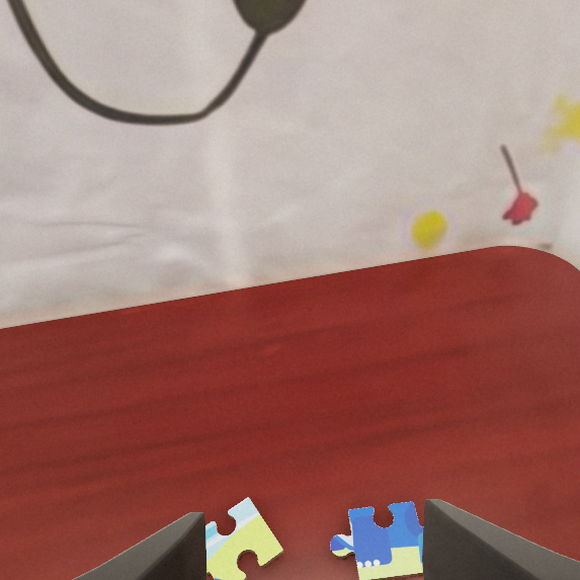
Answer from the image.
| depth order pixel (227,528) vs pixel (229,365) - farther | pixel (229,365) |
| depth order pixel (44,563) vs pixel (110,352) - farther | pixel (110,352) |
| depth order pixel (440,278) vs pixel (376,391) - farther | pixel (440,278) |
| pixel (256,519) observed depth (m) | 0.230 |
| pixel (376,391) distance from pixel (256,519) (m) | 0.092 |
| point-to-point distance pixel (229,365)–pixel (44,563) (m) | 0.128 |
